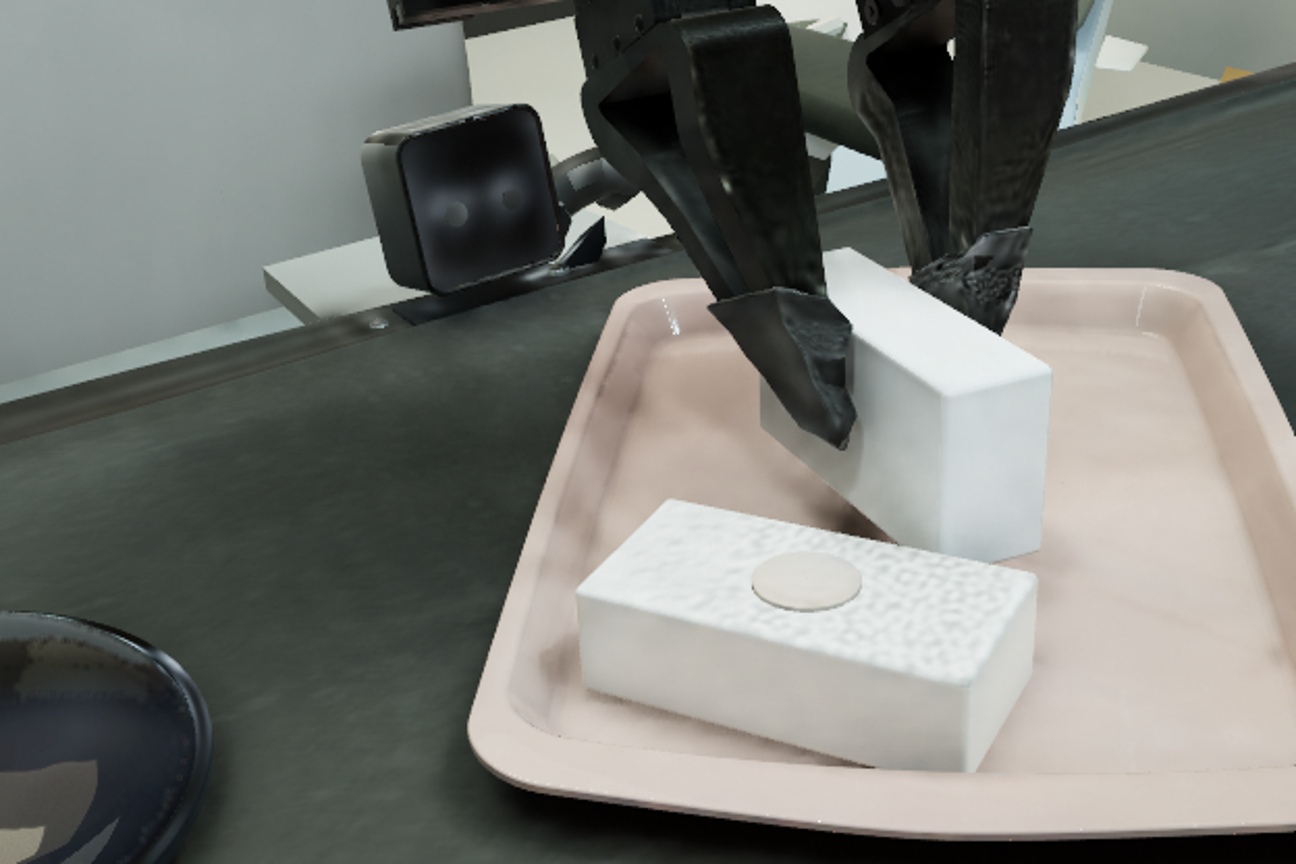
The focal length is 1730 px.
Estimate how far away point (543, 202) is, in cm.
48.3
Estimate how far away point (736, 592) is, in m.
0.298
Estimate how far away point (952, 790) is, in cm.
26.5
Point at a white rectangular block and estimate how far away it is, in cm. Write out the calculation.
Position in the image: (692, 601)
Opposite edges: (575, 592), (1025, 684)
Apparent size = √((1025 − 575)² + (684 − 592)²) = 459 px
Physical size ≈ 7.8 cm
Depth = focal length × physical size / apparent size = 1730 × 7.8 / 459 = 29.4 cm
